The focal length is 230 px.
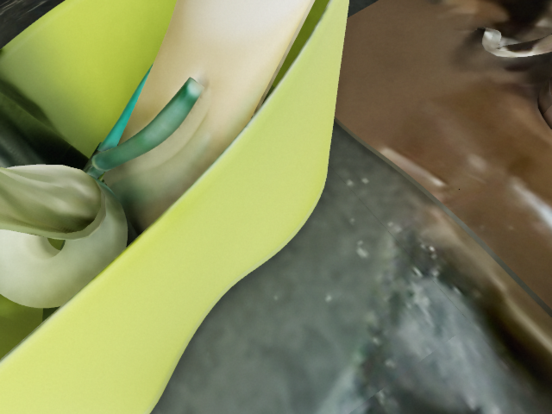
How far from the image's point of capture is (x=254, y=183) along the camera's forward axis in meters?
0.115

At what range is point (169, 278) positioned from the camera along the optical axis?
0.107m

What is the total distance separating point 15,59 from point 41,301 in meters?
0.193

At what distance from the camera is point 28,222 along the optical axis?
0.386 ft

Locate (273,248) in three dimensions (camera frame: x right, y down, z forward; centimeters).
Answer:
(-0.2, 3.5, 19.4)

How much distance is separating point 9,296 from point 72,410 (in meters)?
0.102

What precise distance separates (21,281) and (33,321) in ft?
0.190

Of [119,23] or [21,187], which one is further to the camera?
[119,23]

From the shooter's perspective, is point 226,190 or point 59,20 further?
point 59,20

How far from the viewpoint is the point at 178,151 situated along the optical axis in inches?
6.31

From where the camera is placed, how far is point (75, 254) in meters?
0.160

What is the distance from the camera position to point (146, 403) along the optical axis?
0.160 metres

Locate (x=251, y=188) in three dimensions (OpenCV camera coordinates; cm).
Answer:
(-1.2, -0.9, 11.6)

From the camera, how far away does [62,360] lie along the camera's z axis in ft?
0.283

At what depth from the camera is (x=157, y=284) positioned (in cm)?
10.2

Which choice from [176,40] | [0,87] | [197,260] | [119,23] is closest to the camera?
[197,260]

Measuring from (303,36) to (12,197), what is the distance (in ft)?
0.786
